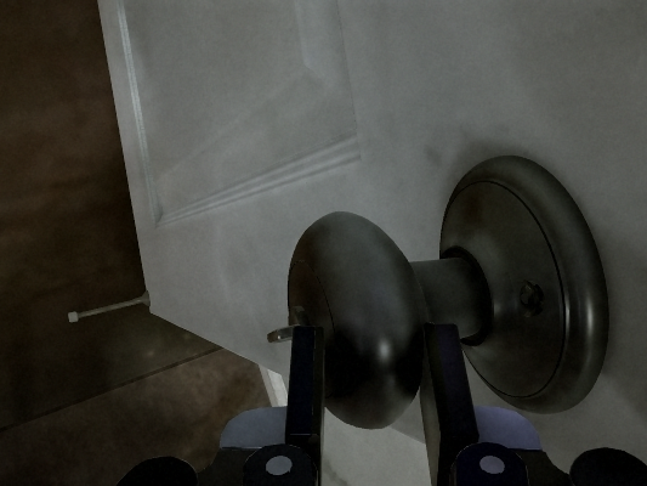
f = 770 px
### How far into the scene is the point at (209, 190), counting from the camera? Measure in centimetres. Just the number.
61

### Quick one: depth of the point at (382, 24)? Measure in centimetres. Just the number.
26

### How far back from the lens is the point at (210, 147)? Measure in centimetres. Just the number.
55

